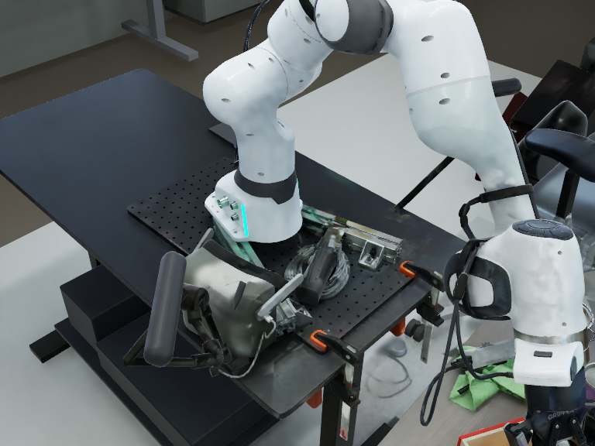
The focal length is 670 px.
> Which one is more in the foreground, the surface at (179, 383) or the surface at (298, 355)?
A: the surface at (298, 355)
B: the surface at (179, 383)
A: the surface at (298, 355)
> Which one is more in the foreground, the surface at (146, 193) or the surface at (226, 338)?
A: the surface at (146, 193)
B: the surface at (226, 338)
B: the surface at (226, 338)
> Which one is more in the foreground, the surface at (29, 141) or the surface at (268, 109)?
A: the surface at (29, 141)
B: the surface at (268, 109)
B: the surface at (268, 109)
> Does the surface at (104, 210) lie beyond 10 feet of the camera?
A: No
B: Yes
A: No
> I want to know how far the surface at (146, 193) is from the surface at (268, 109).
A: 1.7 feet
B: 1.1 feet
A: 1.7 feet
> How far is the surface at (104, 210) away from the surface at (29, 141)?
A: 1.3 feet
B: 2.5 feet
A: 1.3 feet
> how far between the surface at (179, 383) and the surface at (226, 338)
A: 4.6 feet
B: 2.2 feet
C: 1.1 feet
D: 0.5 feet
B: 2.2 feet
